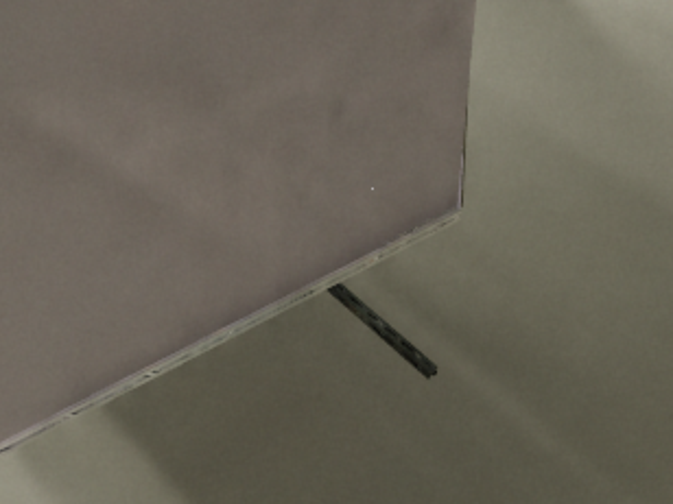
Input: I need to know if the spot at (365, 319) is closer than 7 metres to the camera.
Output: Yes
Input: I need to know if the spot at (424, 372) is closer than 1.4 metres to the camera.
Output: No
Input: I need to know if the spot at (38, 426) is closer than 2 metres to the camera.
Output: No
